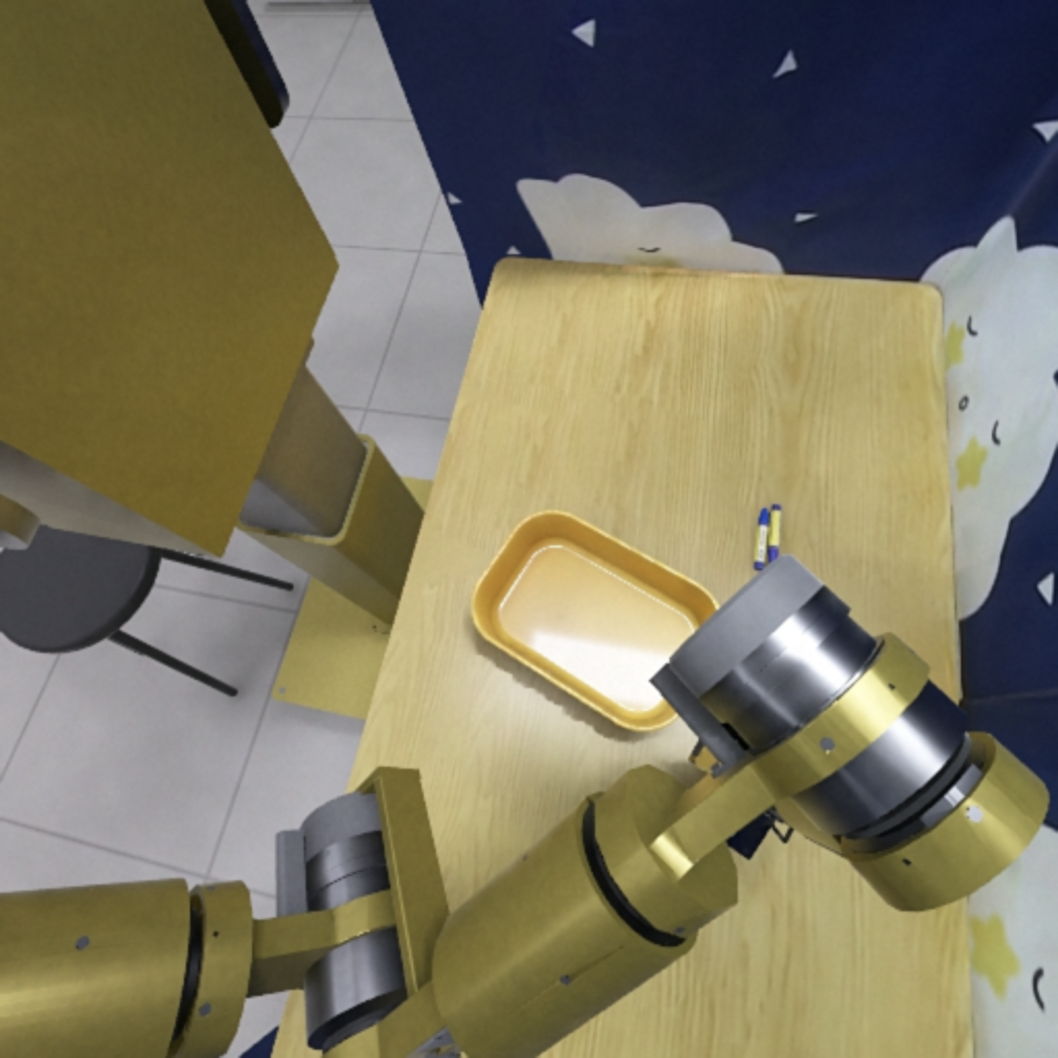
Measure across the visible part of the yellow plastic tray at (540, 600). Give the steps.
Actual size ≈ 16.4 cm
Edges: (557, 685), (634, 547)
Size in pixels = √((634 - 557)² + (685 - 547)²) = 158 px
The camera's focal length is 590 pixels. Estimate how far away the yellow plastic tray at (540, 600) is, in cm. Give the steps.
Distance from the camera = focal length · actual size / size in pixels = 590 · 16.4 / 158 = 61.2 cm
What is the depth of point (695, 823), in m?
0.213
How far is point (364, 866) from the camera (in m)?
0.347
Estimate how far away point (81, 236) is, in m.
0.313
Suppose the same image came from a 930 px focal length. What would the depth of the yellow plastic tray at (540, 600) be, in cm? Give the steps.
Distance from the camera = focal length · actual size / size in pixels = 930 · 16.4 / 158 = 96.5 cm
